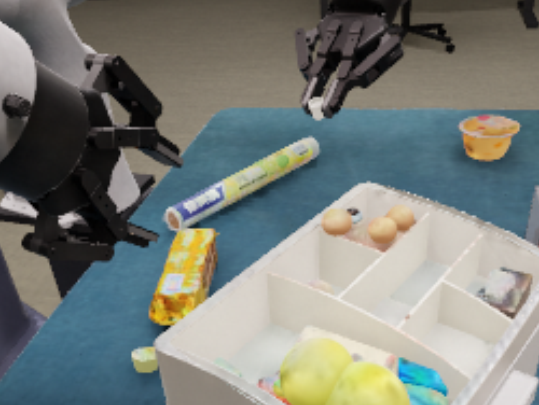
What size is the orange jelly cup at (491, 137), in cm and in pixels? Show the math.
Real size ≈ 6.9 cm
Opposite edges: (464, 137), (510, 137)
Size in pixels = 510 − 464 = 46 px
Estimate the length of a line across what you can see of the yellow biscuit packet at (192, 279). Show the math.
Real size ≈ 5.7 cm
Opposite edges: (163, 268), (209, 285)
Size in pixels = √((209 − 163)² + (285 − 268)²) = 49 px
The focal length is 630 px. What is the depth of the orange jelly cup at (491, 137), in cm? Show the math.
Depth = focal length × real size / size in pixels = 630 × 6.9 / 46 = 94.5 cm
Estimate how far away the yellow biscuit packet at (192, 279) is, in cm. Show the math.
Depth = focal length × real size / size in pixels = 630 × 5.7 / 49 = 73.3 cm
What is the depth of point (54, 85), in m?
0.341
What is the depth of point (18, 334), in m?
0.958
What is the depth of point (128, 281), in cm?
81.0
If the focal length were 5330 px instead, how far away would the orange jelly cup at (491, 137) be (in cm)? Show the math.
Depth = focal length × real size / size in pixels = 5330 × 6.9 / 46 = 799.5 cm
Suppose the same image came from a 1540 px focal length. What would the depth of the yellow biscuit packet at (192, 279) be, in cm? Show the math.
Depth = focal length × real size / size in pixels = 1540 × 5.7 / 49 = 179.1 cm
